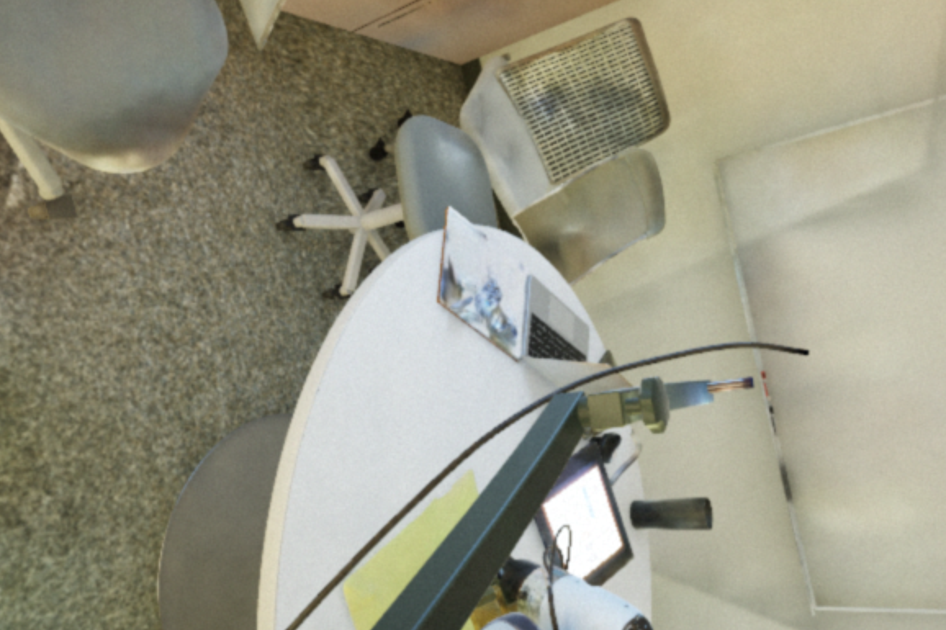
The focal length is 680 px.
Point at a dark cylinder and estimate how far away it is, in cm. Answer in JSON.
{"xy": [645, 511], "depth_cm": 180.5}
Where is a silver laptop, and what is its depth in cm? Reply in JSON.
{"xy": [562, 331], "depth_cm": 159.6}
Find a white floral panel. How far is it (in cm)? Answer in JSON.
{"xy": [488, 283], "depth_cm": 133.3}
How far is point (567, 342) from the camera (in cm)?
160.8
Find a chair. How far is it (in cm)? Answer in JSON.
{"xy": [459, 162], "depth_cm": 183.7}
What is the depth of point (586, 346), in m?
1.714
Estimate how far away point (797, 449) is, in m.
2.632
